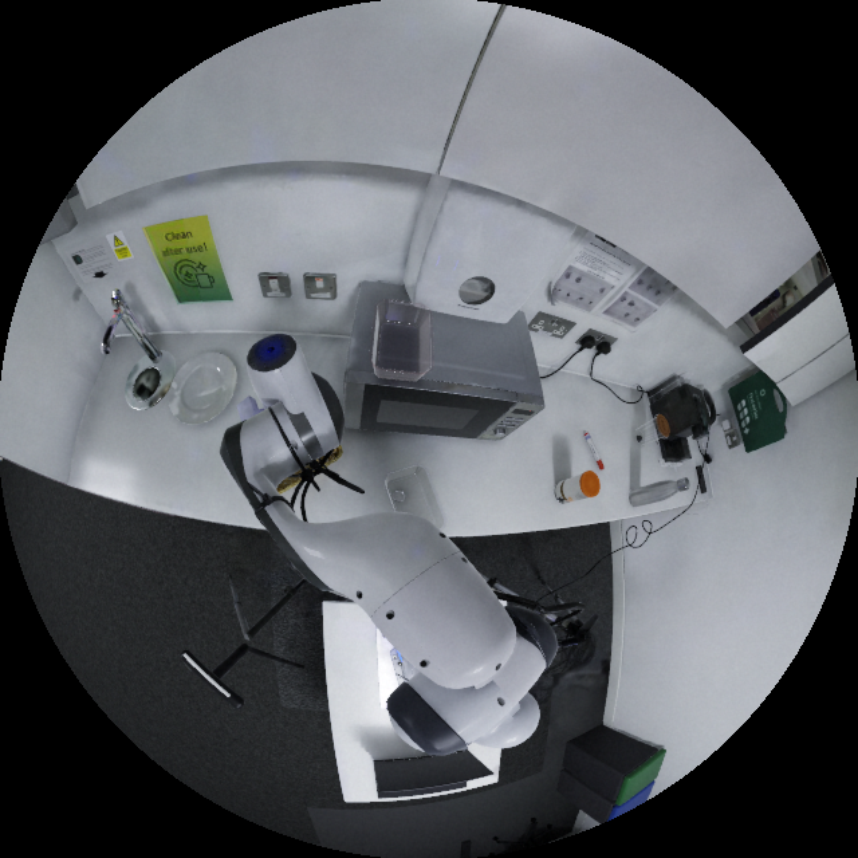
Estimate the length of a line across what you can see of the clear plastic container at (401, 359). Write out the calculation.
True size: about 12.0 cm
Edge pixels: (370, 339), (433, 339)
Apparent size = 433 - 370 = 63 px
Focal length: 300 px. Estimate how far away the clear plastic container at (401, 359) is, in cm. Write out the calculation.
Distance from the camera = focal length * true size / apparent size = 300 * 12.0 / 63 = 57.1 cm
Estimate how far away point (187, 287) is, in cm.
56.4
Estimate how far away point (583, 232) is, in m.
0.501
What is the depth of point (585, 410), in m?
1.008
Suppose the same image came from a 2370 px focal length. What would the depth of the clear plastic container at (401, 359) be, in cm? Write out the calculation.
Distance from the camera = focal length * true size / apparent size = 2370 * 12.0 / 63 = 451.4 cm
